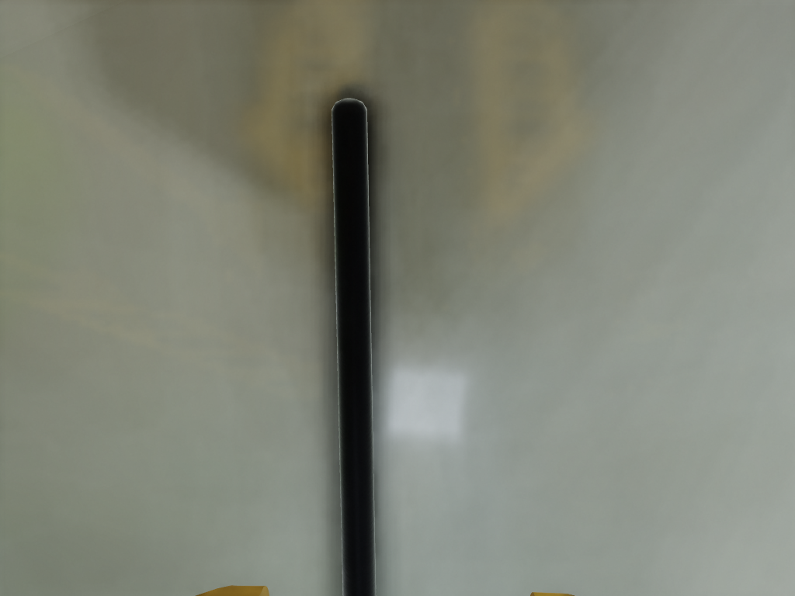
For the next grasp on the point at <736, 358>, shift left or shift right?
Right.

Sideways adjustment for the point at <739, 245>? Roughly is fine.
0.05 m to the right.

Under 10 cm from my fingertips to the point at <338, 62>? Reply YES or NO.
YES.

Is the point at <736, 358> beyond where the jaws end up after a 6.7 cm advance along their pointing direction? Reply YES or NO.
NO.

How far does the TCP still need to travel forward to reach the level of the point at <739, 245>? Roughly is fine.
About 0.04 m.

